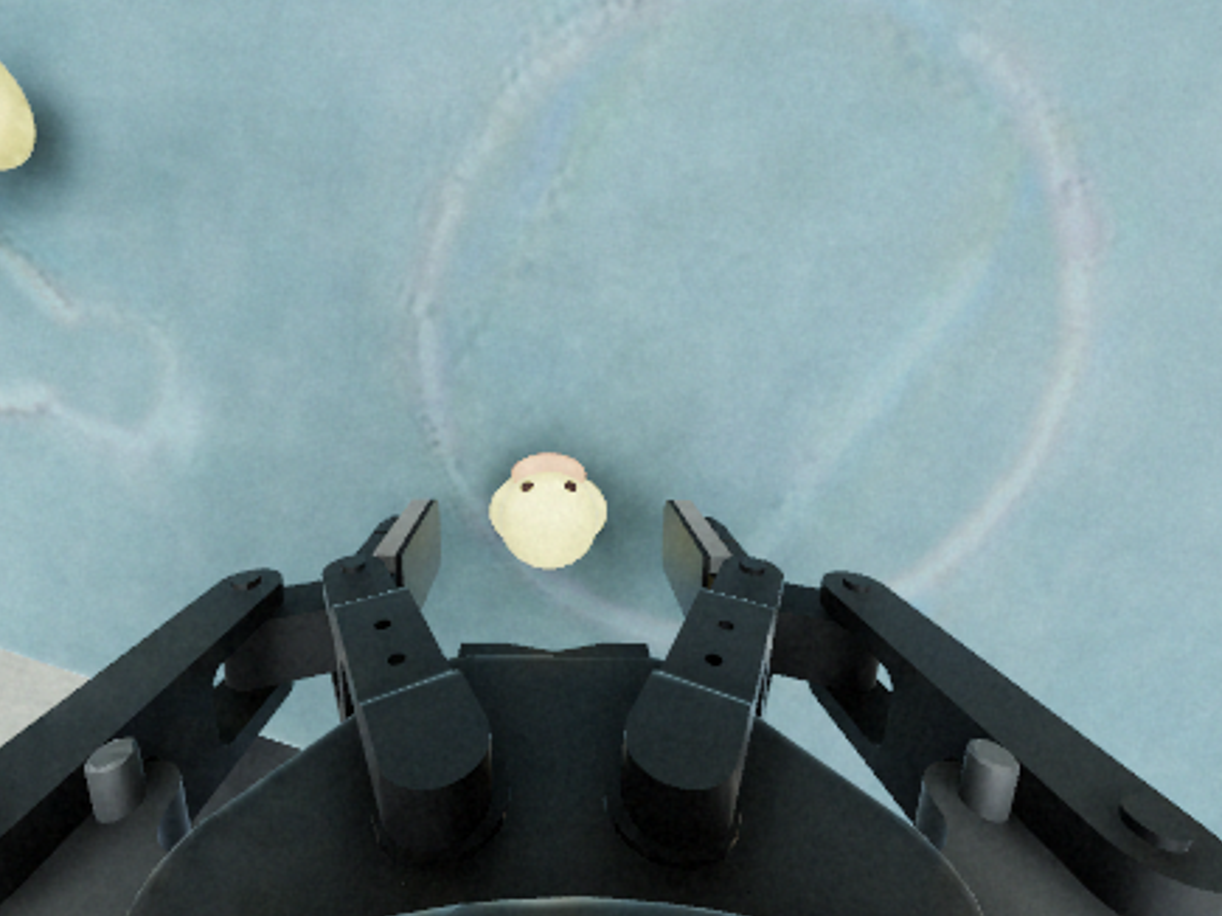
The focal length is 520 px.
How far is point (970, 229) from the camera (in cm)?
16.2
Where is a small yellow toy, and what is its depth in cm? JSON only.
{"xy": [543, 504], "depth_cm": 14.6}
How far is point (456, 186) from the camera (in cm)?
15.7
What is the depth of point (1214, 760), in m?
0.206
